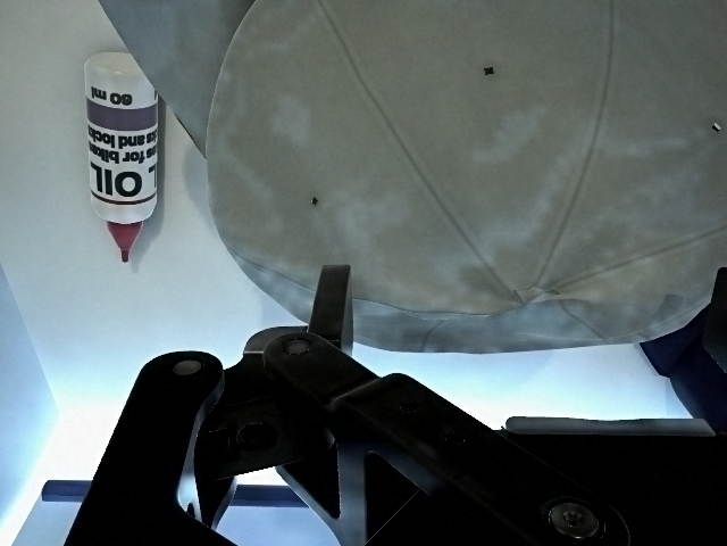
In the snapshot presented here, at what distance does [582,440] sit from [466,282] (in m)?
0.082

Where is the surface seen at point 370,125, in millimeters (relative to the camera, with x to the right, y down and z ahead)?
(2, -39, 170)

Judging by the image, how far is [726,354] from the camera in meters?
0.146

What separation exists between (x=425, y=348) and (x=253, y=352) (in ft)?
0.394

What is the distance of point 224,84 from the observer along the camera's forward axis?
0.204 metres

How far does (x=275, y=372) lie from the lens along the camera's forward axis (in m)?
0.109

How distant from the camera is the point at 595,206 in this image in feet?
0.531

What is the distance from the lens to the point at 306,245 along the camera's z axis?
0.604 feet

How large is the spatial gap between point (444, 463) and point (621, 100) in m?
0.116

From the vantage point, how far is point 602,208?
16.2 centimetres

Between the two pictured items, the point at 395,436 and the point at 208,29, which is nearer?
the point at 395,436

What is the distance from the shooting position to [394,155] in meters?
0.167

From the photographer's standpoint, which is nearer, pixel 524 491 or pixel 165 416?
pixel 524 491

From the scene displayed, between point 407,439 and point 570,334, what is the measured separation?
0.124 meters

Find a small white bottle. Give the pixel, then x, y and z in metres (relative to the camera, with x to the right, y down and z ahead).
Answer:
(128,130), at (-0.140, -0.085, 0.382)

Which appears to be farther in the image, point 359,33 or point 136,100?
point 136,100

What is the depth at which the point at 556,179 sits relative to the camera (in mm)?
158

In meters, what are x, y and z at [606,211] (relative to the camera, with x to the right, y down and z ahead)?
(0.062, -0.016, 0.163)
